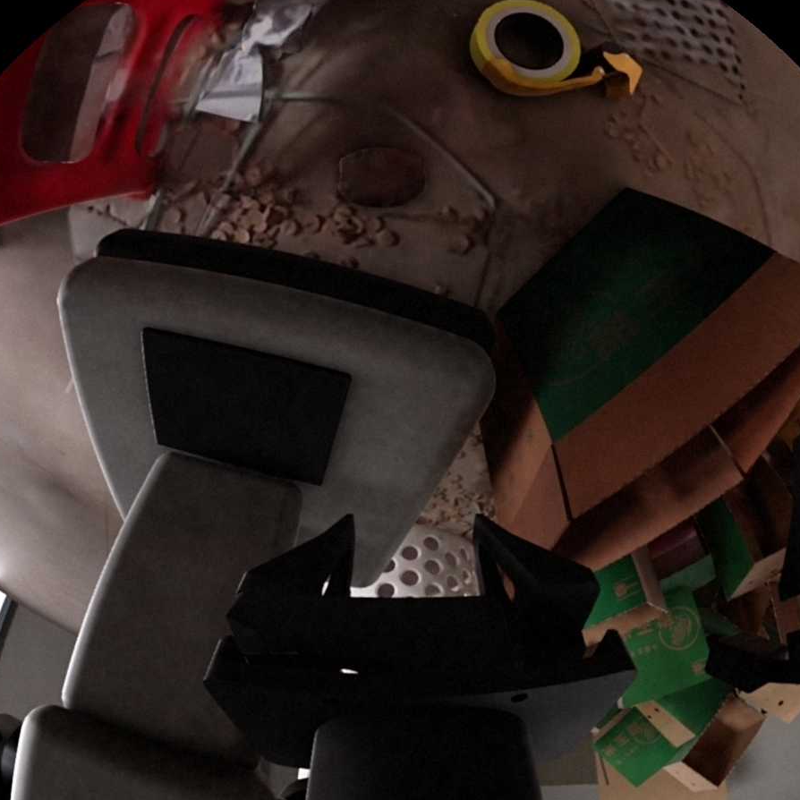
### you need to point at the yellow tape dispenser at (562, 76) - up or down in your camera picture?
up

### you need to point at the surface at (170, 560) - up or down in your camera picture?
down

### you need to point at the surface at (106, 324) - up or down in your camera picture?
up

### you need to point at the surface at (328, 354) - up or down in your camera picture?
up

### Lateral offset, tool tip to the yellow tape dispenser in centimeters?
right 15.2cm

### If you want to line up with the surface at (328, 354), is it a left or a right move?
left

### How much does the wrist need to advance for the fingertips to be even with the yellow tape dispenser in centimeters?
approx. 22.1cm

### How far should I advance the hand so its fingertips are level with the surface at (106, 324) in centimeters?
approx. 15.0cm

